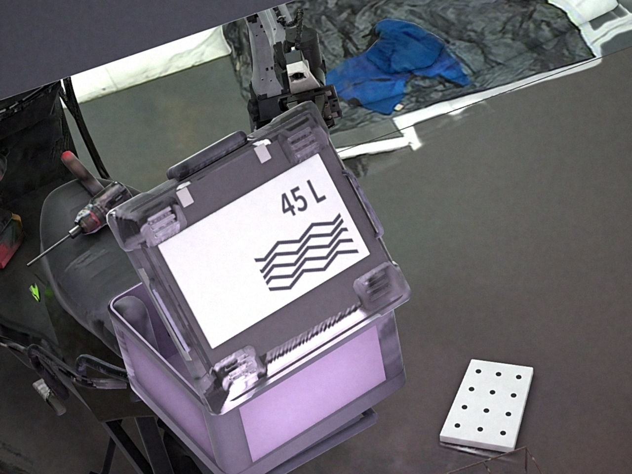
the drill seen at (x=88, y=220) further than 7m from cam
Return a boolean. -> false
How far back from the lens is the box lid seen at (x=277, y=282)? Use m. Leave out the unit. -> 3.30
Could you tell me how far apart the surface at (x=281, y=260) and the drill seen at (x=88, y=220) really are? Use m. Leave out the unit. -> 0.86
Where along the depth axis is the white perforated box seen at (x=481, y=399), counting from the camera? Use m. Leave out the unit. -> 4.72
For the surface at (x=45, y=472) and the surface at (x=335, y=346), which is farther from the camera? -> surface at (x=45, y=472)
